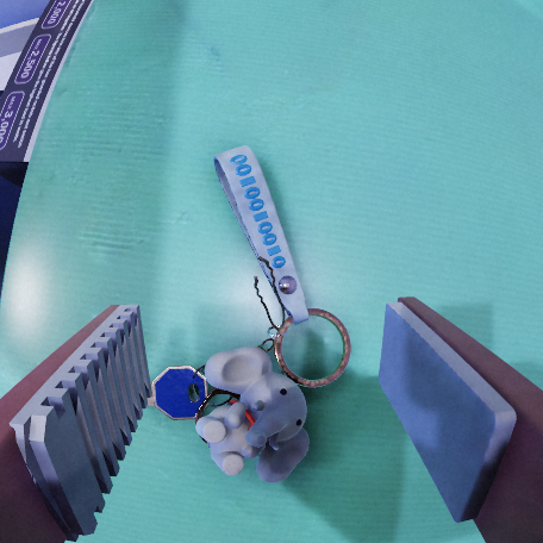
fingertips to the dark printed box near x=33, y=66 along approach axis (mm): 126
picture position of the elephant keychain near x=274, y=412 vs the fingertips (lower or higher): lower
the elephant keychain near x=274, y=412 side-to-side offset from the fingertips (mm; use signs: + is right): 5
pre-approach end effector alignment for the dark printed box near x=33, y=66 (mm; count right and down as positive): [-128, -109]
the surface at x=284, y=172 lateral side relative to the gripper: right
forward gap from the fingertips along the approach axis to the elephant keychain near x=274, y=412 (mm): 39
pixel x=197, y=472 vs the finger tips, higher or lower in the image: lower
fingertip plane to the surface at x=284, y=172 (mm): 103
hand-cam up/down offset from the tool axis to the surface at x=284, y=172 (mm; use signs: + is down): -37
